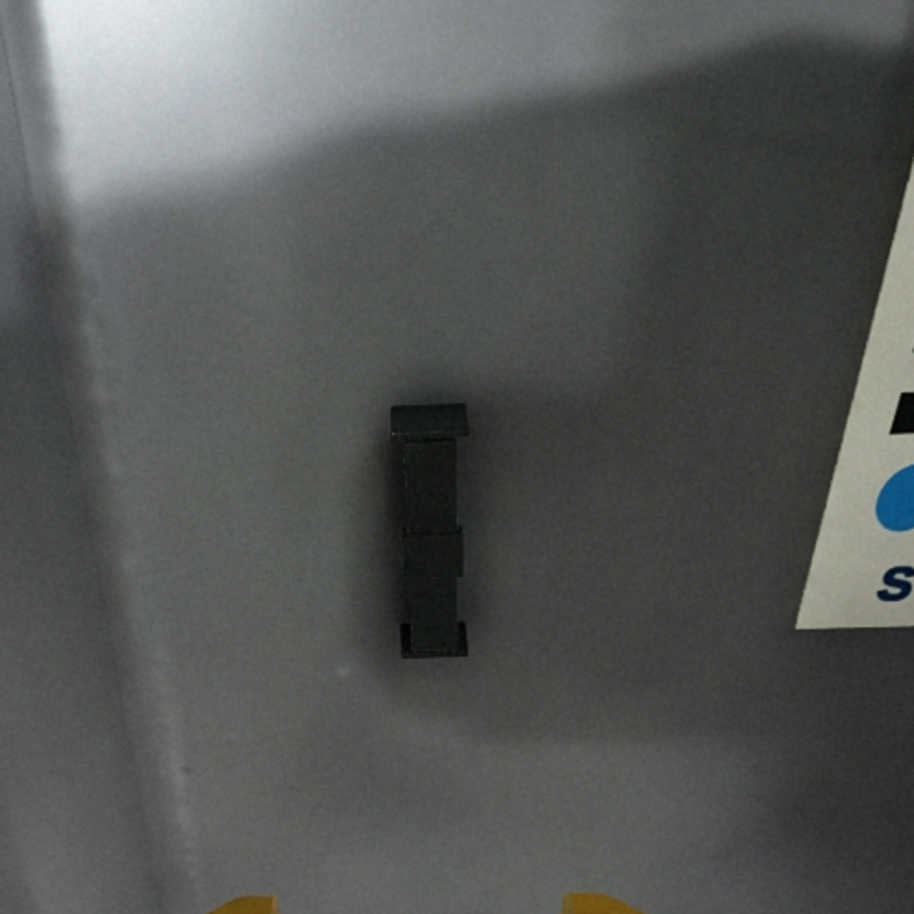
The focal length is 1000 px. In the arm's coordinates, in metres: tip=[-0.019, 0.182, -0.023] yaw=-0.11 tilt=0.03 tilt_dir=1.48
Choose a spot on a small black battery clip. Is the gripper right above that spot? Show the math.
Small black battery clip: pixel (443, 554)
Going straight down, the gripper lands at: (407, 562)
Error right in the image ~ 0.005 m
Error up in the image ~ 0.002 m
Image right, in the arm's axes = (cos(yaw), sin(yaw)) = (cos(-0.11), sin(-0.11)) = (0.994, -0.110)
Image up, in the arm's axes = (-sin(yaw), cos(yaw)) = (0.110, 0.994)
Move = error right * image right + error up * image up = 0.005 * (0.994, -0.110) + 0.002 * (0.110, 0.994) = (0.005, 0.001) m
Target = tip + move = (-0.019, 0.182) + (0.005, 0.001) = (-0.014, 0.183) m
Distance to move = sqrt(0.005**2 + 0.001**2) = 0.005 m
Lined up (within 0.02 m)? 0.005 < 0.02, so yes
